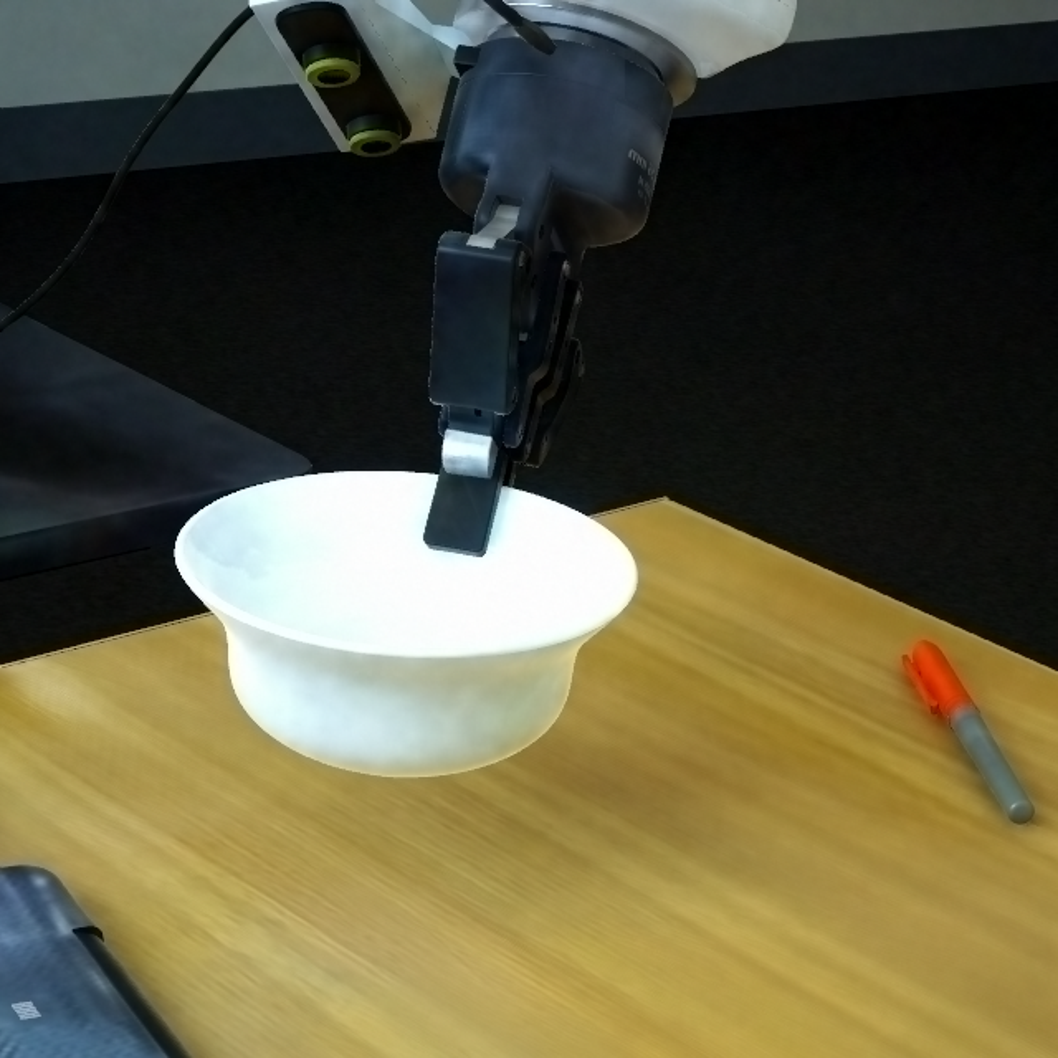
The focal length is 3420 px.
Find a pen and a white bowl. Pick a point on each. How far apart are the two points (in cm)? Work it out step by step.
Pen: pixel (986, 746), depth ≈ 122.2 cm
White bowl: pixel (424, 700), depth ≈ 105.5 cm
Gap in the image plane ≈ 19.7 cm
Depth gap = 122.2 - 105.5 = 16.7 cm
Total distance = sqrt(gap in the image plane^2 + depth gap^2) = sqrt(19.7^2 + 16.7^2) = 25.8 cm
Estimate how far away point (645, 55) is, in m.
1.179
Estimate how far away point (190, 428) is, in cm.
152.0
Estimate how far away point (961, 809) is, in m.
1.196
